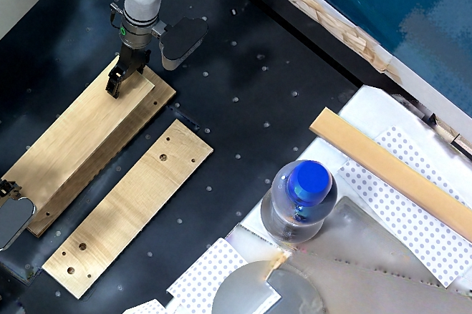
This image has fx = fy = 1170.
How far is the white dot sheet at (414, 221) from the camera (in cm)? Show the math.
True size ≈ 25.9 cm
Opposite edges: (356, 163), (463, 269)
Apparent size = sqrt((463 - 356)^2 + (269 - 163)^2) = 151 px
Depth = focal length * true size / apparent size = 1170 * 25.9 / 151 = 200.7 cm
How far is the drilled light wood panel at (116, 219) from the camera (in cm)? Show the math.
True size ≈ 37.5 cm
Opposite edges: (59, 283), (194, 134)
Apparent size = sqrt((194 - 59)^2 + (283 - 134)^2) = 201 px
Depth = focal length * true size / apparent size = 1170 * 37.5 / 201 = 218.3 cm
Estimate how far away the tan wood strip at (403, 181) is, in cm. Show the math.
True size ≈ 4.9 cm
Opposite edges: (397, 191), (413, 168)
Apparent size = sqrt((413 - 397)^2 + (191 - 168)^2) = 28 px
Depth = focal length * true size / apparent size = 1170 * 4.9 / 28 = 204.8 cm
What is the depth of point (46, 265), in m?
2.12
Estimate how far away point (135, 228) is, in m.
2.13
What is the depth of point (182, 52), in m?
1.88
